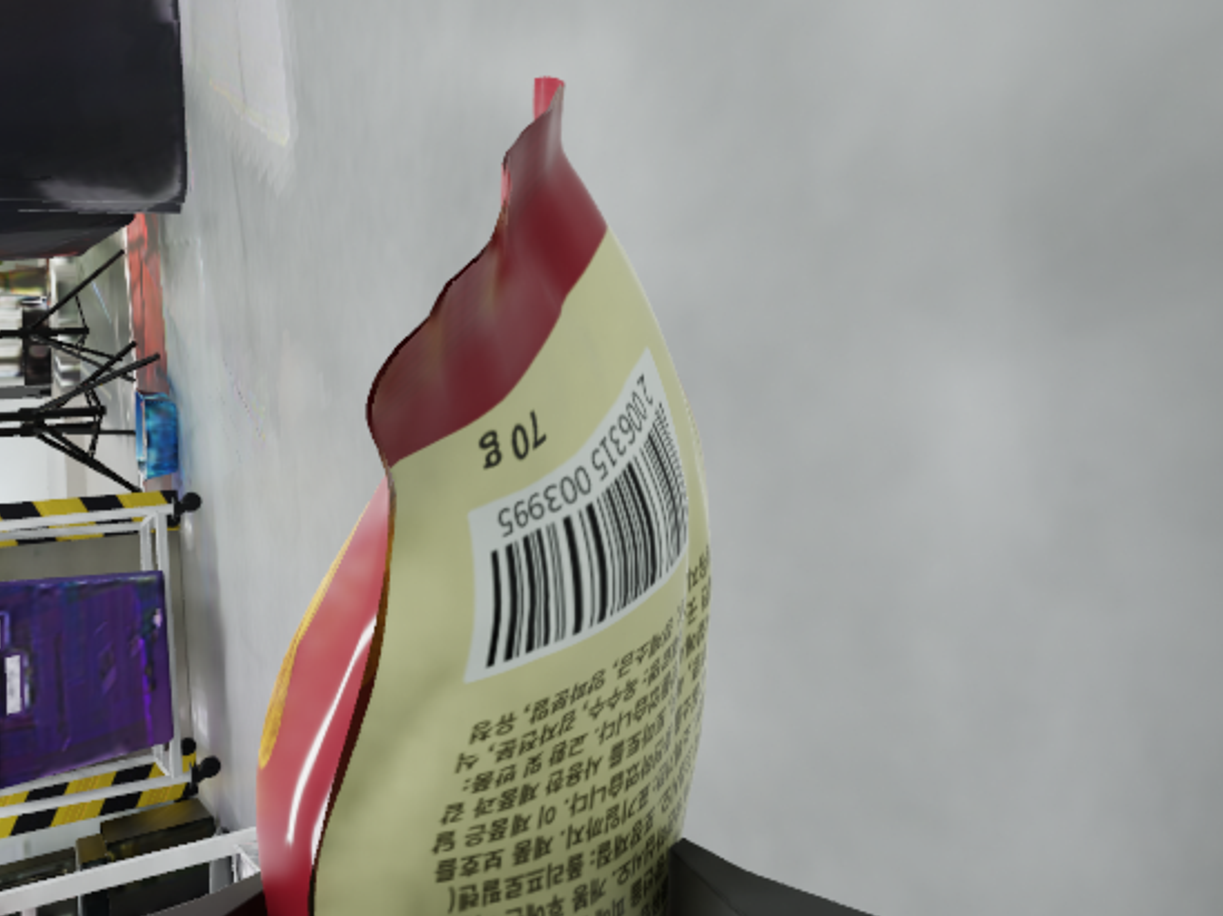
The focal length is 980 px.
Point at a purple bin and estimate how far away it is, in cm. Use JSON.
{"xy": [105, 703], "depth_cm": 175.9}
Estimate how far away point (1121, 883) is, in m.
0.318
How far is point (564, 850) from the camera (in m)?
0.125
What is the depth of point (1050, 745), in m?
0.339
